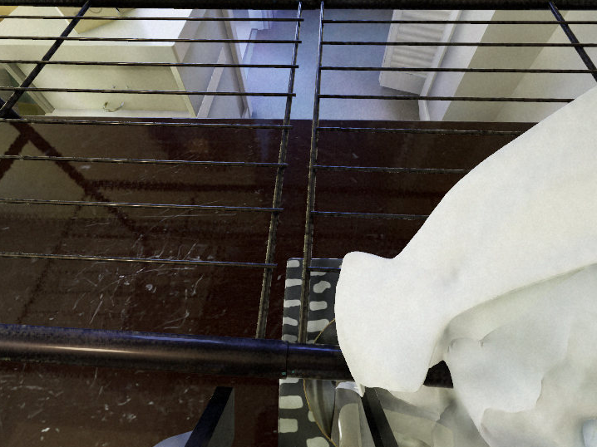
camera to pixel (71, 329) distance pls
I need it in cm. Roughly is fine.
around 13 centimeters

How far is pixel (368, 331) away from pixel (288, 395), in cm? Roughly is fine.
around 6 centimeters

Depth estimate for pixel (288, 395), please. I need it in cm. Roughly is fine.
around 12 centimeters

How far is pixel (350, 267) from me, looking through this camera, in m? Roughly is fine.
around 0.11 meters

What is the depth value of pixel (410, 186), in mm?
around 330 millimeters

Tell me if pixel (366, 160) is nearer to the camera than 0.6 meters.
yep

